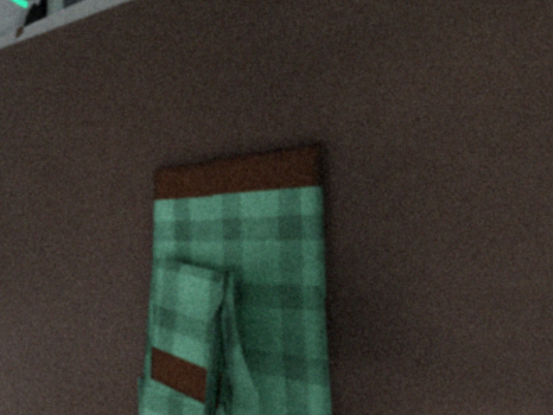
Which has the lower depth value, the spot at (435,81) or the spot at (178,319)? The spot at (435,81)
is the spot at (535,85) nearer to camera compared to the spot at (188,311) Yes
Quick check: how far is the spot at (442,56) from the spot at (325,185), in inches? 3.2 inches
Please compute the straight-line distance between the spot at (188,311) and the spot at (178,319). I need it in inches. 0.4 inches
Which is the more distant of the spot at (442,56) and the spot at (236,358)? The spot at (442,56)
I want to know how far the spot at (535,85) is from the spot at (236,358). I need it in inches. 6.7 inches
